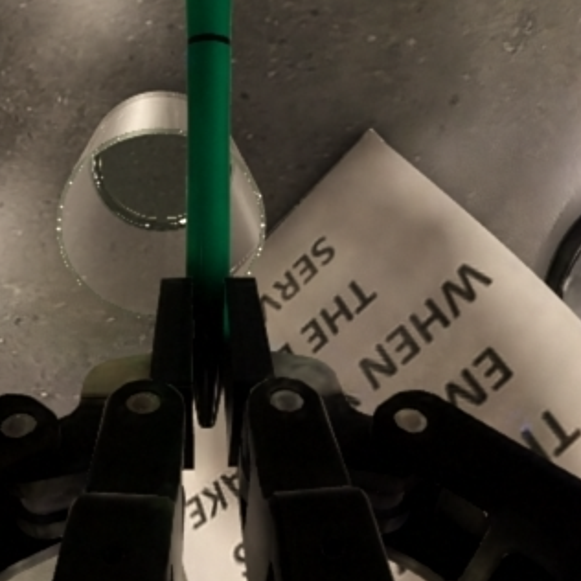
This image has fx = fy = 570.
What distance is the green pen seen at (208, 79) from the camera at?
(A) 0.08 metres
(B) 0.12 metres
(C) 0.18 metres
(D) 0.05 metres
B
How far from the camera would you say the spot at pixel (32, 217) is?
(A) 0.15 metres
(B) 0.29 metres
B
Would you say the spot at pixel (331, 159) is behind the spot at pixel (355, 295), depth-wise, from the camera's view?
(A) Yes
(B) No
A
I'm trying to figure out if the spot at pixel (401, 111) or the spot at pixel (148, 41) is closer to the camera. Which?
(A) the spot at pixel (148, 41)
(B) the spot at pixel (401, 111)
A
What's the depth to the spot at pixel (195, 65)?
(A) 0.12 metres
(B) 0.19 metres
A
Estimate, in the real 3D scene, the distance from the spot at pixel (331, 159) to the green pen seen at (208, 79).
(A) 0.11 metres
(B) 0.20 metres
B
